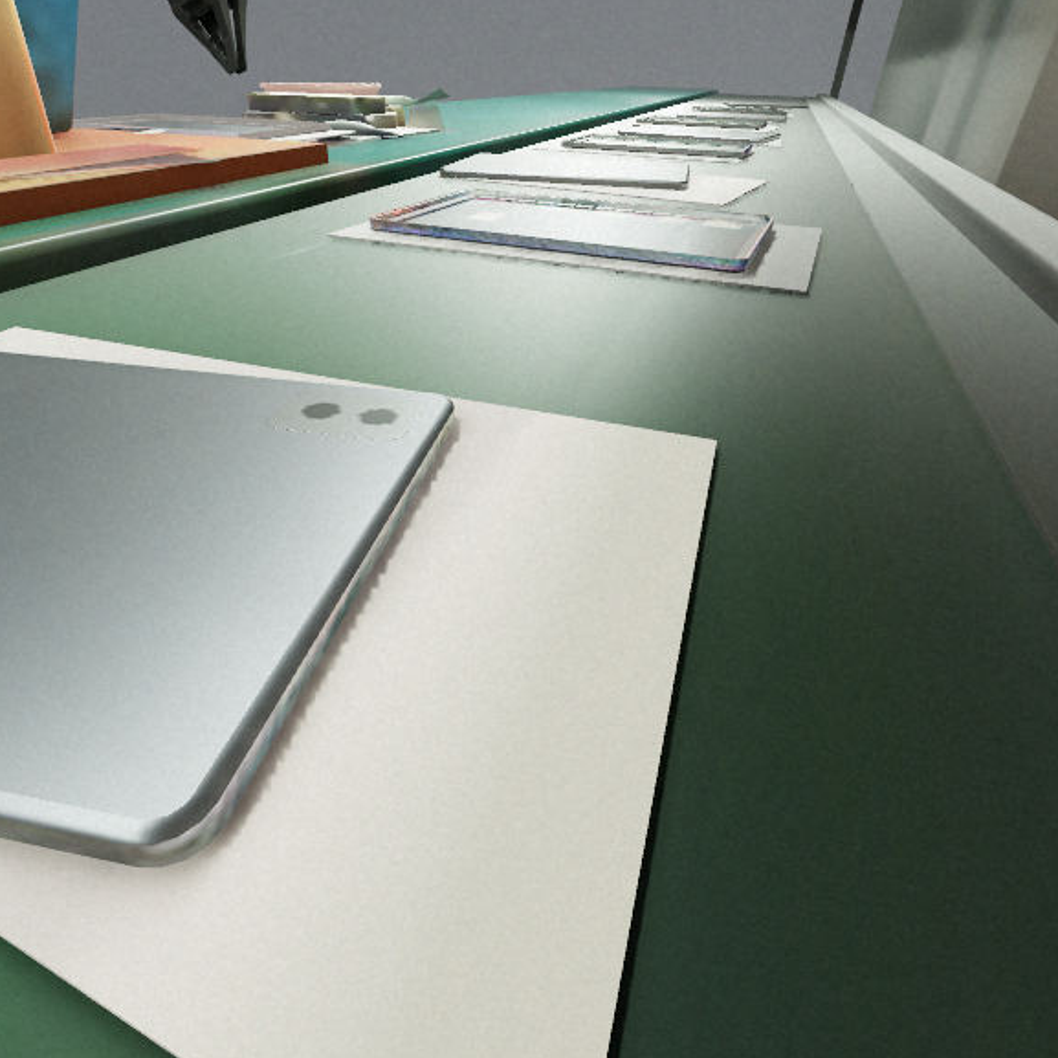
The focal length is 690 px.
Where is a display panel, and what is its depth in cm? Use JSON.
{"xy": [664, 235], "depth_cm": 48.6}
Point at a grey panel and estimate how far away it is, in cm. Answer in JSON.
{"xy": [134, 516], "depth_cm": 16.4}
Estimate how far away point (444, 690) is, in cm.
13.2
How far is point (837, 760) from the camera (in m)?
0.124
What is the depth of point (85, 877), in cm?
10.0
